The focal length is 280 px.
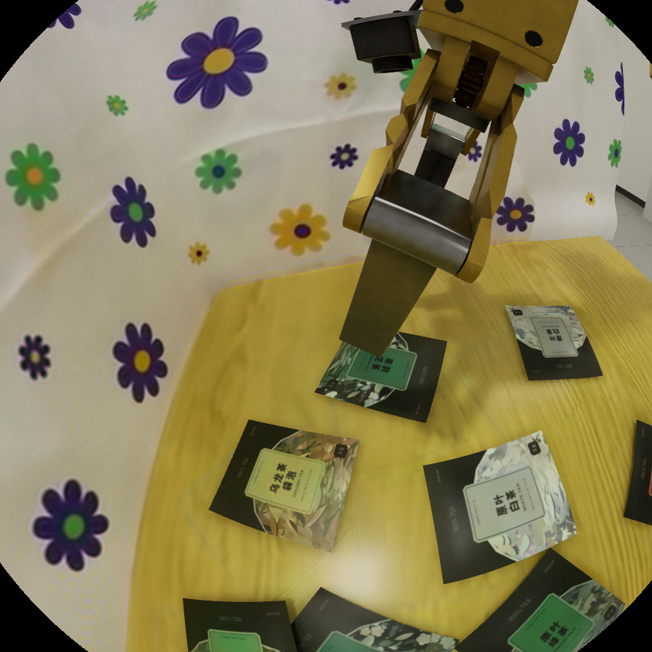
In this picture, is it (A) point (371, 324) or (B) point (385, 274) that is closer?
(B) point (385, 274)

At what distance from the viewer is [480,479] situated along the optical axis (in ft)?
0.448

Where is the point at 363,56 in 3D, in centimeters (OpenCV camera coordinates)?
(1.4, -10.4, 7.3)

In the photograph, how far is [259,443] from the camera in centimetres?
18.9

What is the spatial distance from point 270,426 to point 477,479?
0.485ft

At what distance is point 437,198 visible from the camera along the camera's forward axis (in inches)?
2.39

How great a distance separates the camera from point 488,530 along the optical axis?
112 mm

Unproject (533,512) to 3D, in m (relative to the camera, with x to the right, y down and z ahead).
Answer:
(0.120, 0.111, 0.108)

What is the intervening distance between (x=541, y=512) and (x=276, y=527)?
0.533ft

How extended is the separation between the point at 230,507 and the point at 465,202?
0.677 feet

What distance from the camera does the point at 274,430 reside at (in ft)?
0.643

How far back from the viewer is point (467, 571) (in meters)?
0.100

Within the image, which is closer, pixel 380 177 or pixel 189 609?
pixel 380 177

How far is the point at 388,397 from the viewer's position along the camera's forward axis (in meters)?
0.197

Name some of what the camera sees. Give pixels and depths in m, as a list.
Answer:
- white tea bag (518, 497): 0.118 m
- green tea bag (546, 559): 0.084 m

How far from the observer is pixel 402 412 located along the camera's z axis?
0.186 metres

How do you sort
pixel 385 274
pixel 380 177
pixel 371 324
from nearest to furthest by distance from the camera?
1. pixel 380 177
2. pixel 385 274
3. pixel 371 324

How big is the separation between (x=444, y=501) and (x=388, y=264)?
142 millimetres
